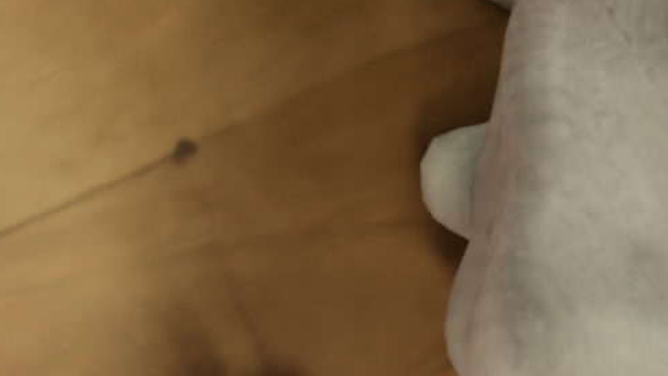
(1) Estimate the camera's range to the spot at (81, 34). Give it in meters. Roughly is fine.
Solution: Looks like 0.26 meters.
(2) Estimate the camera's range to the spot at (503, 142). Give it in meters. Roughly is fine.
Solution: Looks like 0.20 meters.
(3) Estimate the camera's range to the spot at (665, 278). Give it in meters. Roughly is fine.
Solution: Looks like 0.18 meters.
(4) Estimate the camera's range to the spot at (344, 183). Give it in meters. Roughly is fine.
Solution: Looks like 0.26 meters.
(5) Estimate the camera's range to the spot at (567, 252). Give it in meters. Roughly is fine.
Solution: Looks like 0.18 meters.
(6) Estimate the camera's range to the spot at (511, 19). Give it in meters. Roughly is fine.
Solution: Looks like 0.21 meters.
